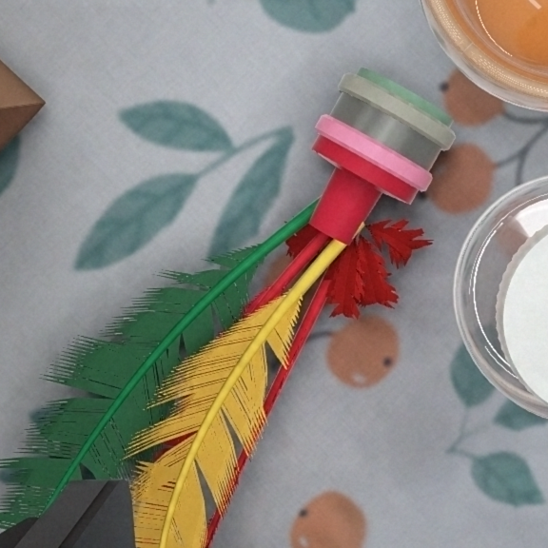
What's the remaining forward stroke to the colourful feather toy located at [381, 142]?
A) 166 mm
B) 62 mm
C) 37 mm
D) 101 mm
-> A
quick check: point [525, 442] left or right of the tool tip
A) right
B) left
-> A
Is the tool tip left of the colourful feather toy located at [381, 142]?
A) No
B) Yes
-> A
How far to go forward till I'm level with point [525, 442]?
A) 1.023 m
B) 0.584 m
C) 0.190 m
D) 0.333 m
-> C
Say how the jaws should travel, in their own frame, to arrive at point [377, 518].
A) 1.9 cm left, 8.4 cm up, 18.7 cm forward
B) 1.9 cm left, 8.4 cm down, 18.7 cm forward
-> B
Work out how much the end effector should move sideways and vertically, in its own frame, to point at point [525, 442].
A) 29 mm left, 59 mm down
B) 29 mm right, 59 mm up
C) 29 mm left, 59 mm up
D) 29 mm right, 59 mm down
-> D
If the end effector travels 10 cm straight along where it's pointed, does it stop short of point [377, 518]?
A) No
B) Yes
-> B
